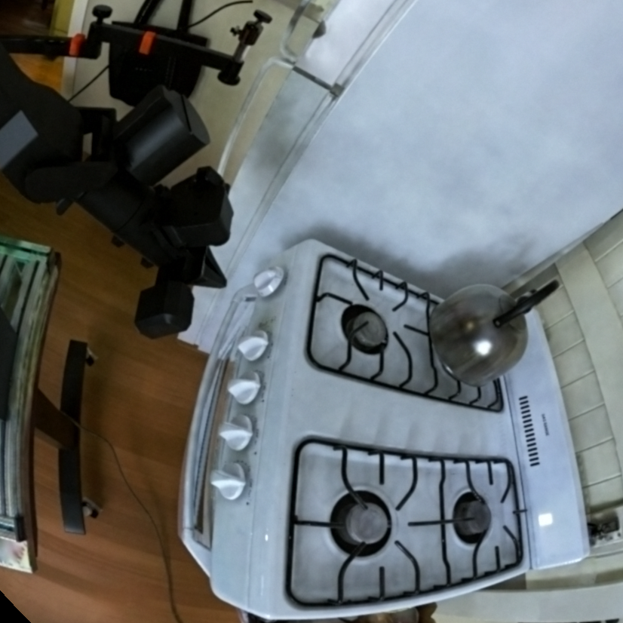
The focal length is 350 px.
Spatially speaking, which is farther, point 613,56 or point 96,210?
point 613,56

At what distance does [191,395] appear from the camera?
128.3 centimetres

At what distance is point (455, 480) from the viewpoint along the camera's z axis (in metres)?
0.528

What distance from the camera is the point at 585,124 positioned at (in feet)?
1.302

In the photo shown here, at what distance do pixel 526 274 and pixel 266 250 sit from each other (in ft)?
2.142

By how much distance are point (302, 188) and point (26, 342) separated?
591 millimetres

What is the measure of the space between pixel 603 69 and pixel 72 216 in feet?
6.302

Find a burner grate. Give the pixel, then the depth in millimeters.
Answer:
(415, 591), 347 millimeters

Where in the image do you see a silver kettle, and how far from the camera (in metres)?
[458, 323], 0.549 metres

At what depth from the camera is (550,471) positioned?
0.514 meters

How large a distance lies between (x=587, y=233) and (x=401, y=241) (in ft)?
1.478

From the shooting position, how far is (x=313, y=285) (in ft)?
1.897

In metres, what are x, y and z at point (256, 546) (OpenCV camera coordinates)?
(-0.078, 0.283, 0.353)

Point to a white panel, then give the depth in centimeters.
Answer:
[265,152], 58.8 centimeters

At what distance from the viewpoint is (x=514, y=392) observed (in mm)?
652

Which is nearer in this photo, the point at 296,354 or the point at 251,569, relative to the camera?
the point at 251,569

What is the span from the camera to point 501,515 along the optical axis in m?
0.522

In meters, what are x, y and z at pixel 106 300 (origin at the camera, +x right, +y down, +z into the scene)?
(-0.860, -0.014, 1.285)

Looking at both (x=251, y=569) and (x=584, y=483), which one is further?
(x=584, y=483)

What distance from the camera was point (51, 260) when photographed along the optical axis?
0.537 meters
